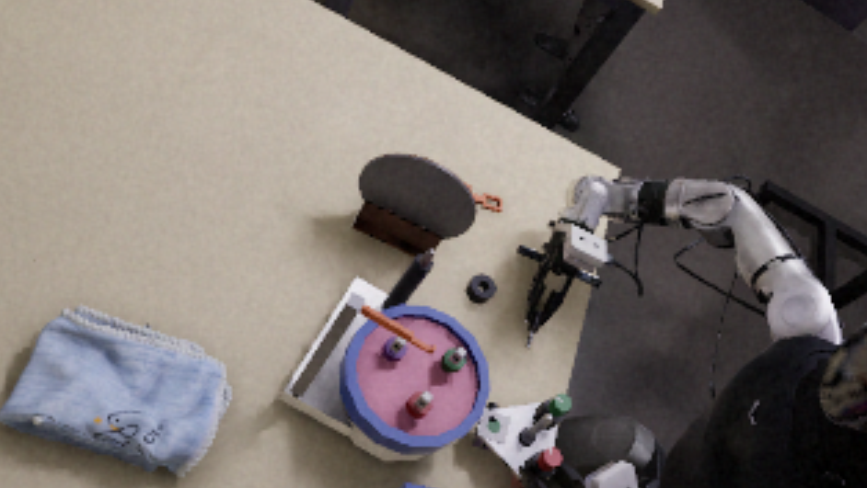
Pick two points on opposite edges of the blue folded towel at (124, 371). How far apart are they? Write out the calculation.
Actual span ≈ 12.4 cm
Edges: (99, 454), (139, 325)
Span in pixels = √((139 - 99)² + (454 - 325)²) = 135 px
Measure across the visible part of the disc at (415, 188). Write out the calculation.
Actual span ≈ 14.0 cm
Edges: (367, 164), (474, 218)
Span in pixels = √((474 - 367)² + (218 - 164)²) = 120 px
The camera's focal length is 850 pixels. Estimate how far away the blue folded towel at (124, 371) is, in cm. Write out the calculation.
Depth = focal length × actual span / span in pixels = 850 × 12.4 / 135 = 78.1 cm
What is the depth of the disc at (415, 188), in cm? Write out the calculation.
Depth = focal length × actual span / span in pixels = 850 × 14.0 / 120 = 99.2 cm
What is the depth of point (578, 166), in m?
1.296
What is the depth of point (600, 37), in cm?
171.3
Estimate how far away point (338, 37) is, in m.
1.201
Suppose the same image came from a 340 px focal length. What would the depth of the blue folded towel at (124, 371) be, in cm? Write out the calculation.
Depth = focal length × actual span / span in pixels = 340 × 12.4 / 135 = 31.2 cm
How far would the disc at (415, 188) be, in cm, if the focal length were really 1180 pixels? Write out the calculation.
Depth = focal length × actual span / span in pixels = 1180 × 14.0 / 120 = 137.7 cm
